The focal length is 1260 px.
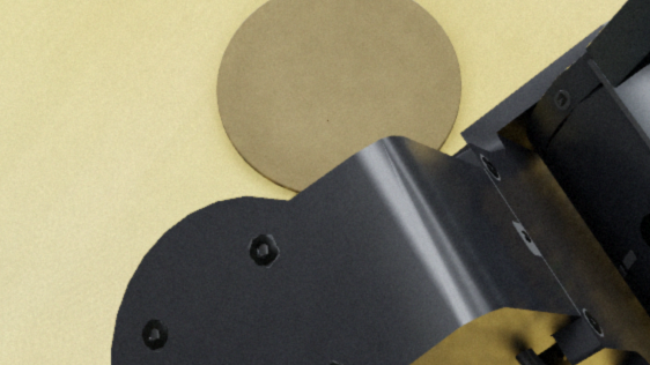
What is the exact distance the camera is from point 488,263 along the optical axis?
0.693 ft

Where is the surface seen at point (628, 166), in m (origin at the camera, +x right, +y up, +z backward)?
(0.063, 0.003, -0.264)

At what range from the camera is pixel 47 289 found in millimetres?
502

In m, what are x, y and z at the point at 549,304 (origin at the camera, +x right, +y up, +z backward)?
(0.040, -0.022, -0.227)

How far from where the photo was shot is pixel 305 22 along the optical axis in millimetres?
540

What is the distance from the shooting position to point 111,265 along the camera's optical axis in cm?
50.5

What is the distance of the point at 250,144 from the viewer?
0.518 m

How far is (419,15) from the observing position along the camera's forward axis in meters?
0.539

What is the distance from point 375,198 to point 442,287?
1.9 cm

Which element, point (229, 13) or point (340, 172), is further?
point (229, 13)

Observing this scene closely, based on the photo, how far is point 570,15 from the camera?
1.770 feet

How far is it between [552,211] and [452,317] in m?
0.088

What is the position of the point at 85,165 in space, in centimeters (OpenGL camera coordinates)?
(-9.9, 0.7, -52.3)

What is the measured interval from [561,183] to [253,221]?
9.4cm

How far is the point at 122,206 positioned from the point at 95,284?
3.5cm

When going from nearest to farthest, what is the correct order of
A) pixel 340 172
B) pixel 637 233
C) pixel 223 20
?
pixel 340 172
pixel 637 233
pixel 223 20

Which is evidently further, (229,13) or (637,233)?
(229,13)

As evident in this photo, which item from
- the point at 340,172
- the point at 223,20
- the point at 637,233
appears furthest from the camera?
the point at 223,20

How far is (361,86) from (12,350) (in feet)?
0.580

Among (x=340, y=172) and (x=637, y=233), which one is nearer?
(x=340, y=172)

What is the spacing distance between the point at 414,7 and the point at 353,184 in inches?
13.31

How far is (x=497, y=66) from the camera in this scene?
0.532m

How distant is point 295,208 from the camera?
0.217 m
